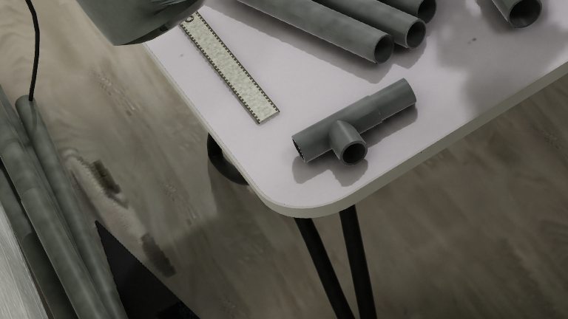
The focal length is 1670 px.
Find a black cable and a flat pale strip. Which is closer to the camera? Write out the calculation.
Black cable: at (36, 45), depth ≈ 181.0 cm
Flat pale strip: at (205, 37), depth ≈ 150.9 cm
Depths: 150.9 < 181.0
Answer: flat pale strip
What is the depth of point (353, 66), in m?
1.432
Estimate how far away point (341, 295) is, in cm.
155.1
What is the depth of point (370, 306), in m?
1.488
